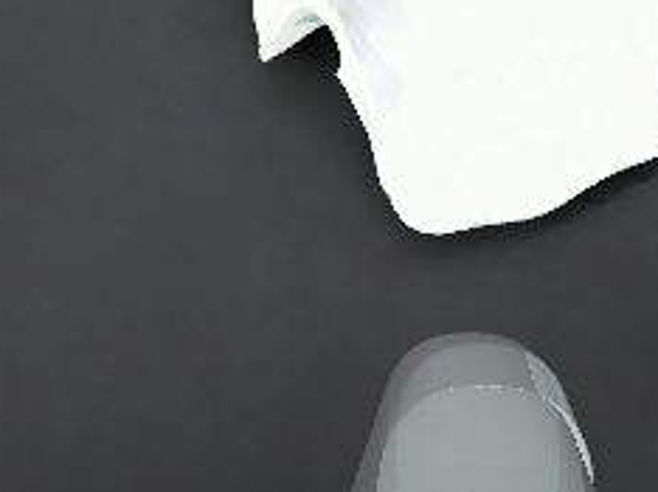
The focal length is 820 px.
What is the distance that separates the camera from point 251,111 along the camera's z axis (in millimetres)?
340

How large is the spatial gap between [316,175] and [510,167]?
84 mm

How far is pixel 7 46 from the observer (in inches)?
13.95

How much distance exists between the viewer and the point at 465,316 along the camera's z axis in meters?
0.330

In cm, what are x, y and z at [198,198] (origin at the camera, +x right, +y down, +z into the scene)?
(-5.2, -1.9, 34.5)

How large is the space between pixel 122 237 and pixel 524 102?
173 millimetres

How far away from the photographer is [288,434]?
34.4cm

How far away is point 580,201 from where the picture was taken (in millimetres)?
320

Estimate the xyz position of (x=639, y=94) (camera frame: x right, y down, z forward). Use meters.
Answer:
(0.110, -0.054, 0.280)

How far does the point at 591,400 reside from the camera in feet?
1.061

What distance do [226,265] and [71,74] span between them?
0.319 feet

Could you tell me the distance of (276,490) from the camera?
34.6 centimetres

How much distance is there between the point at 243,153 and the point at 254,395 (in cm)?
9.9

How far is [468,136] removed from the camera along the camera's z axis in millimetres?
284

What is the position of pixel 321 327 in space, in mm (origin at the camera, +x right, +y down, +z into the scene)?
(-2, 34, 340)

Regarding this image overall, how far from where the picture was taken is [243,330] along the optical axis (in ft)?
1.132

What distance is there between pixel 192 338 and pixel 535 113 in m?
0.167
